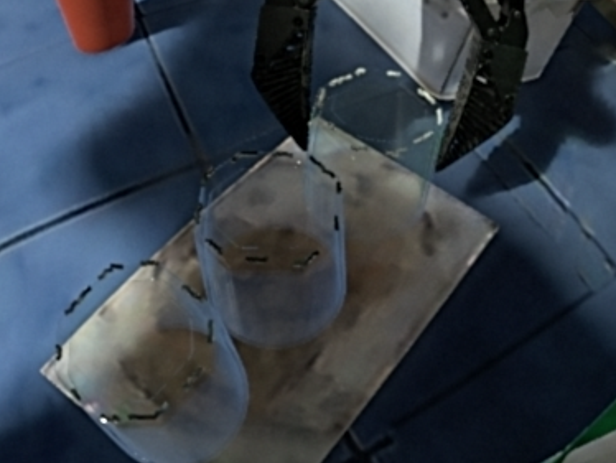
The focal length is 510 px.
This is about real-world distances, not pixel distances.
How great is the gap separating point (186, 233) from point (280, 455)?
0.434 ft

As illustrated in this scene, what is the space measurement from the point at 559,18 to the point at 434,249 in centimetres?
21.2

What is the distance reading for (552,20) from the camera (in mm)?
329

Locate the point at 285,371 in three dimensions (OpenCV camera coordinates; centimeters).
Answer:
(-1.2, 6.7, 24.1)

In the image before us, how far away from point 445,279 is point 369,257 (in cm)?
4.3

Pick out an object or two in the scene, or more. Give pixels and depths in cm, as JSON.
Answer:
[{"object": "clear glass", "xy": [180, 411], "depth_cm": 16.7}, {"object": "orange cup", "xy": [99, 15], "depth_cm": 36.0}, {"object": "stained chopping board", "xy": [338, 368], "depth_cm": 24.2}]

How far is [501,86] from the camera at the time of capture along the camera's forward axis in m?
0.23

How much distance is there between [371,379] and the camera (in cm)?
23.9

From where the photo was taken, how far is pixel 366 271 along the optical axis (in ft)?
0.90

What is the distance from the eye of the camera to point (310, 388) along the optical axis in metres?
0.24

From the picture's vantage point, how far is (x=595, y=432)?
15.0 centimetres

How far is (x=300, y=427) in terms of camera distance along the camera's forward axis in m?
0.23

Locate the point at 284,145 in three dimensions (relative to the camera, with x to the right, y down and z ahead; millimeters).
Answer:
(-16, -54, 324)

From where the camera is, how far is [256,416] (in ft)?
0.75
